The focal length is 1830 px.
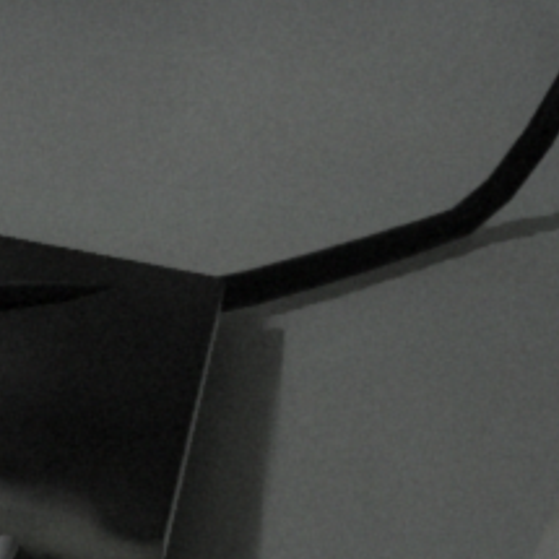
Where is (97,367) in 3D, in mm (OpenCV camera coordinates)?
(-27, 13, 271)

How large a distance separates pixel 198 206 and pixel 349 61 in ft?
0.45

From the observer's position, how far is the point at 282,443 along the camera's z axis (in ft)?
0.93

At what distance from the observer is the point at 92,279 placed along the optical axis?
0.30 metres

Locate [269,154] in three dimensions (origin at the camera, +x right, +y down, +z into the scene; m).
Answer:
(-0.002, -0.028, 0.410)

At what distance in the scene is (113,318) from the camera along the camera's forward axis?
28.9 centimetres

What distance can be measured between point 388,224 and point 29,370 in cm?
13.2

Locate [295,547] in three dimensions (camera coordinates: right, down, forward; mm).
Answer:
(2, 37, 255)

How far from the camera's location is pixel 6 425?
9.83 inches

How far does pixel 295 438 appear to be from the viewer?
0.29 meters

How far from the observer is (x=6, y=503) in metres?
0.23

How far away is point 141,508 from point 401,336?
10.4 centimetres

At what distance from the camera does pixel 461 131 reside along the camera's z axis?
45.3 centimetres

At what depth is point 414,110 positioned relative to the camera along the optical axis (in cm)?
46.3

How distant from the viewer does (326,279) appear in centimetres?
34.0

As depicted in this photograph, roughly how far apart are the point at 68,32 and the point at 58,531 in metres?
0.26

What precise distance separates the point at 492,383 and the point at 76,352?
0.08 m
